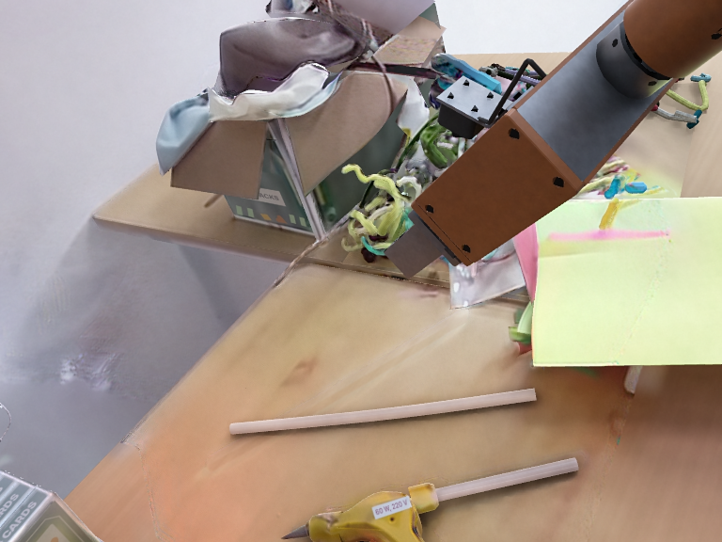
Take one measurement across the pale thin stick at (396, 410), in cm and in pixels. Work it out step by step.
Actual size ≈ 30.5 cm
Edges: (229, 430), (535, 395)
Size in the image = sqrt((535 - 229)^2 + (430 - 395)^2) = 308 px
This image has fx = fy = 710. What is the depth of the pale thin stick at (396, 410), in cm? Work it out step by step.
Distance = focal length * actual size / size in the image = 710 * 30.5 / 308 = 70.3 cm
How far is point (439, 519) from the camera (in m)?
0.584
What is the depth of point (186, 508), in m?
0.666
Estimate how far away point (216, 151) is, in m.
0.894
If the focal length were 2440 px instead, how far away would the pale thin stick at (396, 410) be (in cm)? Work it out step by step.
Distance = focal length * actual size / size in the image = 2440 * 30.5 / 308 = 241.6 cm
